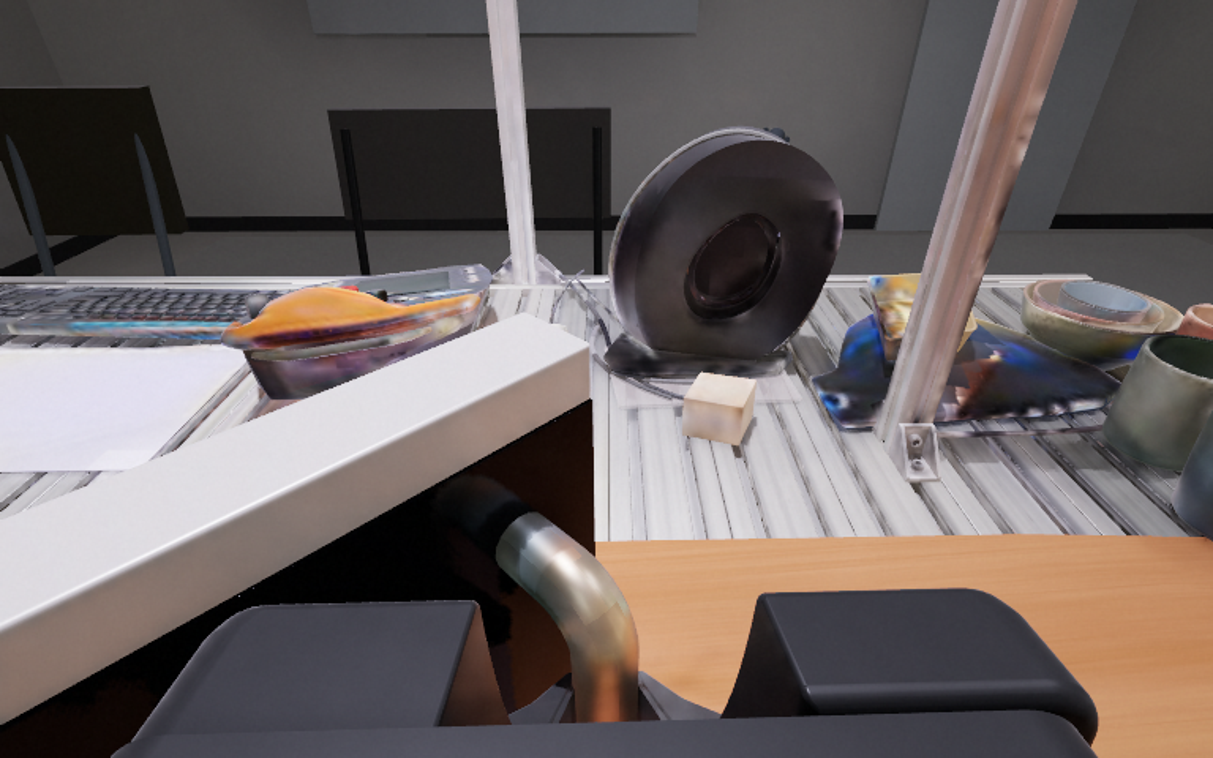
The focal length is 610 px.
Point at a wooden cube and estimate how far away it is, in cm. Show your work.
Position in the image: (730, 408)
Edges: (713, 440), (722, 376)
Size in pixels = sqrt((722 - 713)**2 + (440 - 376)**2) = 65 px
Actual size ~ 5.8 cm
Depth = focal length * actual size / size in pixels = 610 * 5.8 / 65 = 54.4 cm
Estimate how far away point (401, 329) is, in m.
0.532
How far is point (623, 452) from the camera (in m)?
0.524
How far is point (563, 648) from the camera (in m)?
0.163
